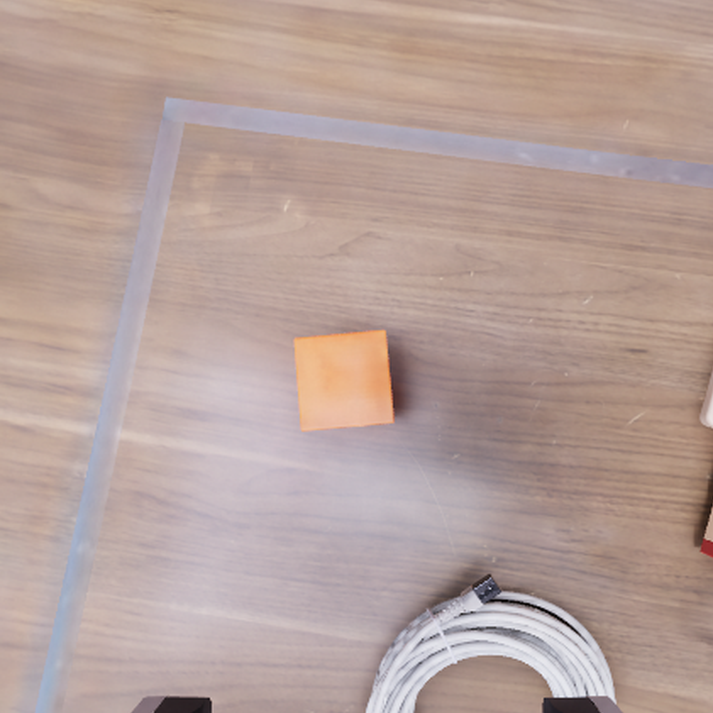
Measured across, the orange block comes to 5cm.
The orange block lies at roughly 23cm from the camera.
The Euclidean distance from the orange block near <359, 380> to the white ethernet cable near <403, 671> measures 18cm.
